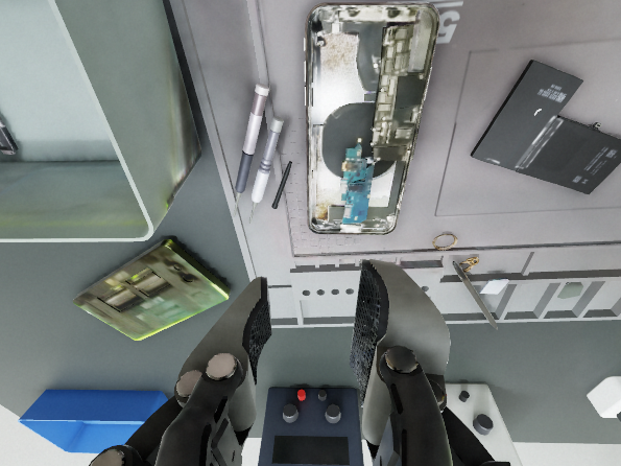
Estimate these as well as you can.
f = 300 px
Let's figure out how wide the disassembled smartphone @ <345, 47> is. About 7 centimetres, judging by the image.
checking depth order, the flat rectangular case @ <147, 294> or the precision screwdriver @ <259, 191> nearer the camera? The precision screwdriver is nearer the lens.
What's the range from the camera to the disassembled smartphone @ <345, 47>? Maybe 16 centimetres.
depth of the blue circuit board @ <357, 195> I'd say 22 centimetres.
